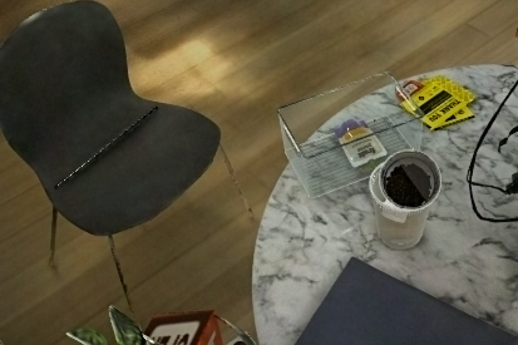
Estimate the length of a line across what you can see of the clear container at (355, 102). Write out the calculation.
Physical size ≈ 28.3 cm
Edge pixels: (287, 155), (422, 110)
Size in the image = sqrt((422 - 287)^2 + (155 - 110)^2) = 142 px
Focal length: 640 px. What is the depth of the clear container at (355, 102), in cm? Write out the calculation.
Depth = focal length * physical size / size in the image = 640 * 28.3 / 142 = 127.5 cm
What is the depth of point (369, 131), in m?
1.364
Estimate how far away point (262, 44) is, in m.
2.815
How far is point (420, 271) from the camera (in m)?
1.139
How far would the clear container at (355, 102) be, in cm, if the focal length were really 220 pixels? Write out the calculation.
Depth = focal length * physical size / size in the image = 220 * 28.3 / 142 = 43.8 cm
